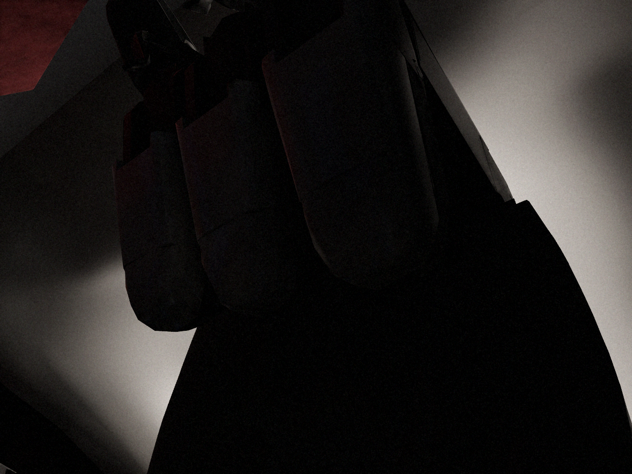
In this image, the depth of the point at 256,339 is roughly 9.1 cm.
In camera coordinates, the point at 325,184 has a depth of 4.5 cm.
Between the point at 215,33 and the point at 448,242, the distance is 5.5 cm.
Measured from the camera, the point at 448,242 is 7.6 cm away.
A string stretched from the point at 517,259 to the point at 569,286 would measure 0.8 cm.
Relative to the camera, the point at 184,253 sits at a depth of 6.5 cm.
In the real scene, the point at 325,184 and the point at 256,339 are separated by 5.5 cm, point to point.
